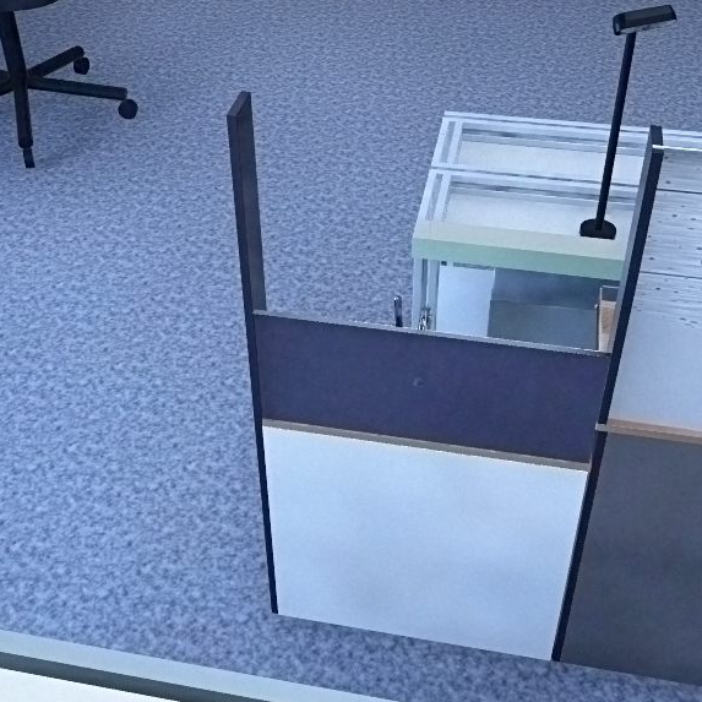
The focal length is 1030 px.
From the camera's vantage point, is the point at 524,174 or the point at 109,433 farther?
the point at 109,433

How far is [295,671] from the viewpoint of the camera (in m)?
1.651

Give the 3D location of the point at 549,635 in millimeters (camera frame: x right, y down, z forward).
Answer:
(309, 442, 1620)

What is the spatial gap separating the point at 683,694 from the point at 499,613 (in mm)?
312

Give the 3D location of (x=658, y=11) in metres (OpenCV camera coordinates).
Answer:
(0.425, -0.469, 1.404)

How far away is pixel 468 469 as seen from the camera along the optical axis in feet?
4.653

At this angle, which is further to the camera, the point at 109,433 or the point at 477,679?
the point at 109,433

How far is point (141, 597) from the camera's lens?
1760mm

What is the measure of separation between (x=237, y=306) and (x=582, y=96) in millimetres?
1427

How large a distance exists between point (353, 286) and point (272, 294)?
0.191 metres

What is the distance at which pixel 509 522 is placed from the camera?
57.92 inches

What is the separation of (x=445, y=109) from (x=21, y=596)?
194.2cm

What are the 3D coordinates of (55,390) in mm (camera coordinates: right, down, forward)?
(-617, 82, 2152)

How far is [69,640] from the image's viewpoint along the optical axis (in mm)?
1698

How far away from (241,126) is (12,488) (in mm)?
1072

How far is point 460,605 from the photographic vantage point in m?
1.618

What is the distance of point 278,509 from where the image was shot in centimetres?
155.4

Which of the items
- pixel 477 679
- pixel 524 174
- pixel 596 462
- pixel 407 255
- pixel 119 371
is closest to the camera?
pixel 596 462

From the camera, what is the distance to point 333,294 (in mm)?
2393

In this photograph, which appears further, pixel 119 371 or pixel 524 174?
pixel 119 371

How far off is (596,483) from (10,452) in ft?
3.861

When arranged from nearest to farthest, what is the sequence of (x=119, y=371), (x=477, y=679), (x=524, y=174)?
(x=477, y=679), (x=524, y=174), (x=119, y=371)

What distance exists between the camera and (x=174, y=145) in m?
2.932
